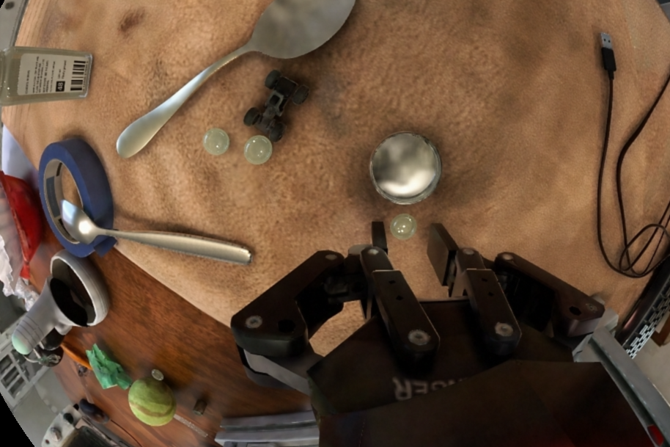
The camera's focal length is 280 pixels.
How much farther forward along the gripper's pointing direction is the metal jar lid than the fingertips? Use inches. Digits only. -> 0.5
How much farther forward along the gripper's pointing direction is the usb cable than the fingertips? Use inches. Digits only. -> 0.4
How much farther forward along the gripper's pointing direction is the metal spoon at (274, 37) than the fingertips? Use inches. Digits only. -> 0.5
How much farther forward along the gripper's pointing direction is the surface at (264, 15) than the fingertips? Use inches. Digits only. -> 0.3
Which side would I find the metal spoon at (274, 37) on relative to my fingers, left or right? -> left
